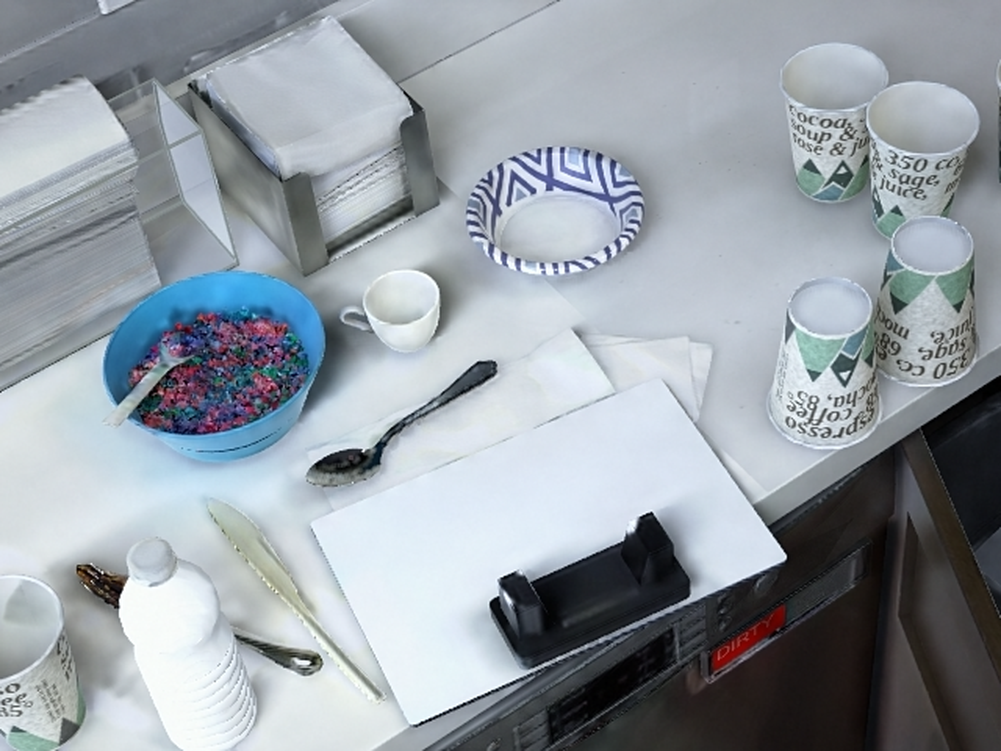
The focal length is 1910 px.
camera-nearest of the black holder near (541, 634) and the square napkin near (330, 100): the black holder
